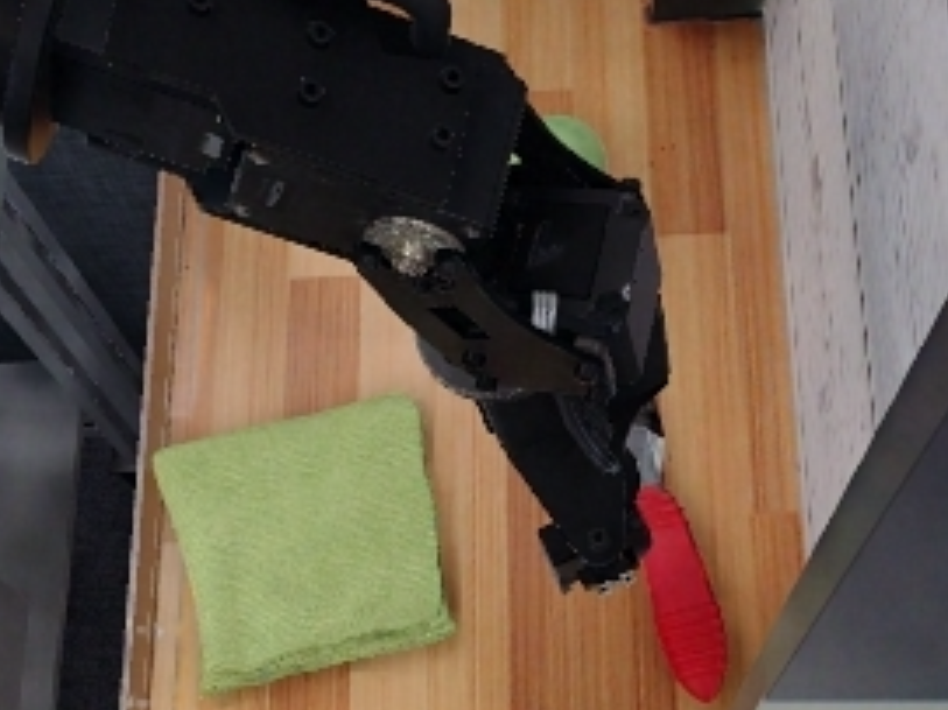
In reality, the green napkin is 10 centimeters wide.
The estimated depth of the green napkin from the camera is 51 centimeters.
